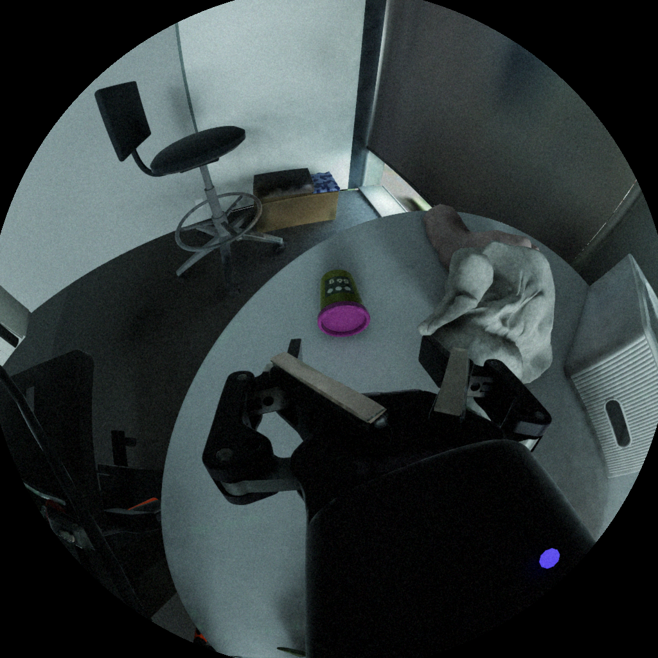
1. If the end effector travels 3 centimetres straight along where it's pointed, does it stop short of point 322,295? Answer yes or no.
Yes
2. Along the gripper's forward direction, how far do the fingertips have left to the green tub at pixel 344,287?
60 millimetres in the pointing direction.
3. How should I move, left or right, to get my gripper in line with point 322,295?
Point 322,295? left.
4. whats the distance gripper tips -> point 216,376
About 150 millimetres.
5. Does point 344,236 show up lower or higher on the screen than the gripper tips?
Point 344,236 is higher in the image.
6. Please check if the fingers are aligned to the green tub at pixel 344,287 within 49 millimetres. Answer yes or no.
Yes
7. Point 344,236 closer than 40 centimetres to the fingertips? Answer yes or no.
Yes
